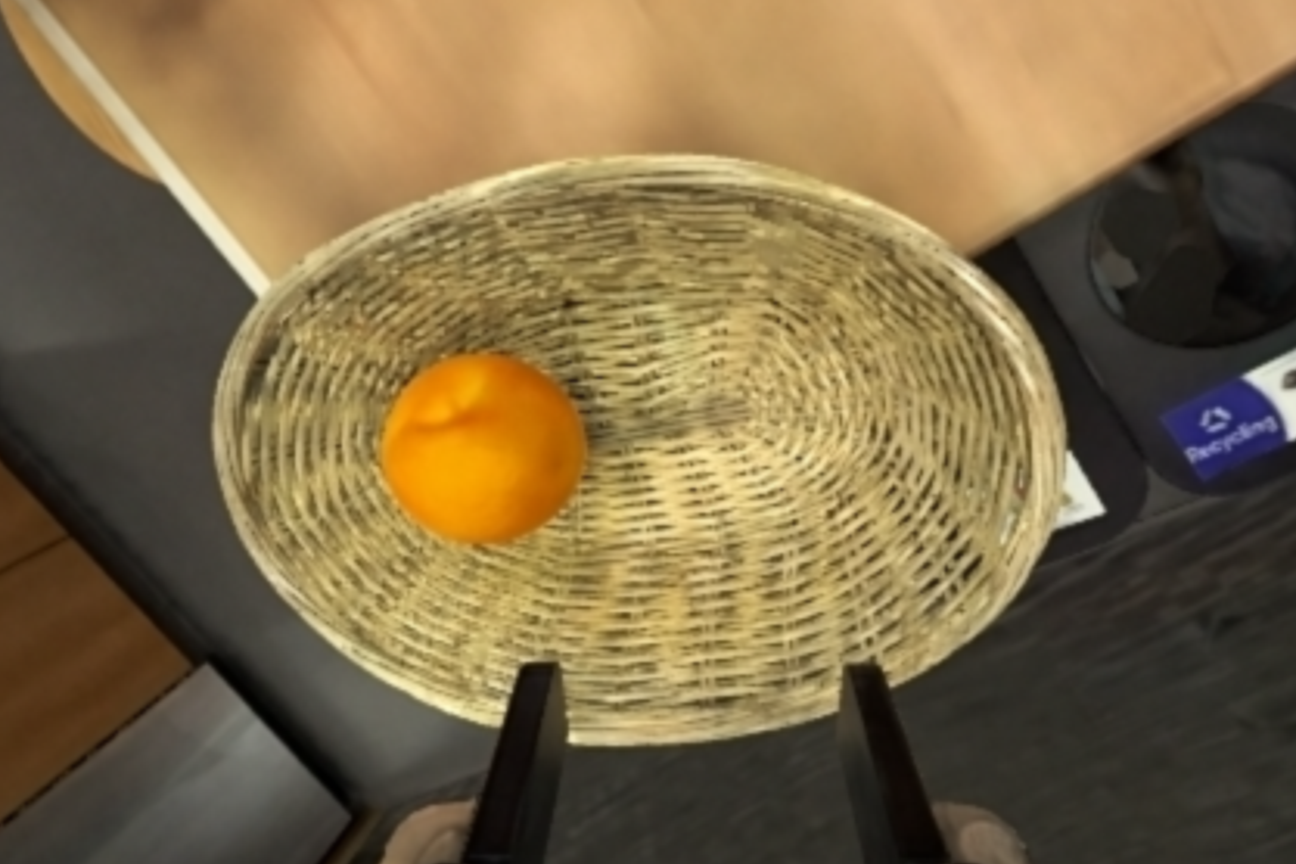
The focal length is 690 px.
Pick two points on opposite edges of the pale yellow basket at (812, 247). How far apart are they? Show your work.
Real span ~ 23.3 cm
Opposite edges: (215, 450), (1066, 450)
Span in the image = 1066 - 215 = 851 px
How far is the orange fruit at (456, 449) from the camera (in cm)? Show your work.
Real span ~ 5.6 cm
Opposite edges: (383, 449), (587, 449)
Span in the image = 587 - 383 = 204 px
Distance from the camera = focal length * real span / span in the image = 690 * 5.6 / 204 = 18.9 cm
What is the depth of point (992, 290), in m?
0.143
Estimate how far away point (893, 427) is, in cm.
20.3
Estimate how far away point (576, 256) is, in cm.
18.7
